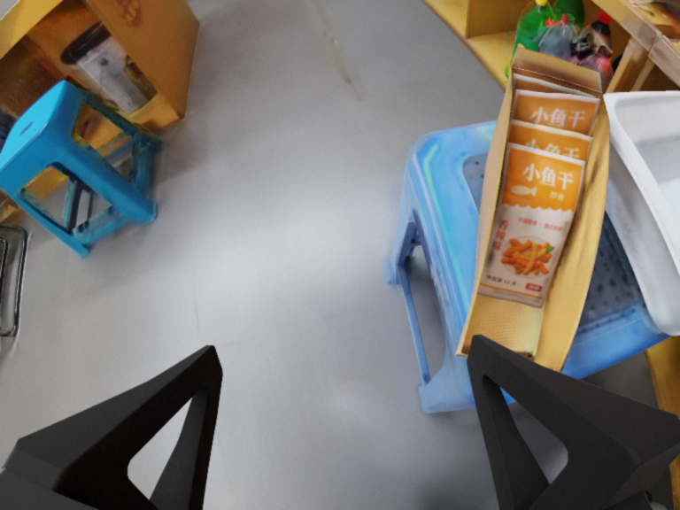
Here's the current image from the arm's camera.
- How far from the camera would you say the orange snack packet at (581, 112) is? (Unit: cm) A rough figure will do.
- I'd say 18 cm.
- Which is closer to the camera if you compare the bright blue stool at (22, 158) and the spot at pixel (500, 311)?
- The spot at pixel (500, 311), by the look of it.
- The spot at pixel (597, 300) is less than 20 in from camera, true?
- Yes.
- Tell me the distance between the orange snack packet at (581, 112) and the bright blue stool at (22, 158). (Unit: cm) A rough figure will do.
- Straight line: 110 cm.
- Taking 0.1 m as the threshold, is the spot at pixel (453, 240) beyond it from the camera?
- Yes.
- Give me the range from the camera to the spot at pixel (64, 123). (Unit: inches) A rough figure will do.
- The spot at pixel (64, 123) sits about 26 in away.
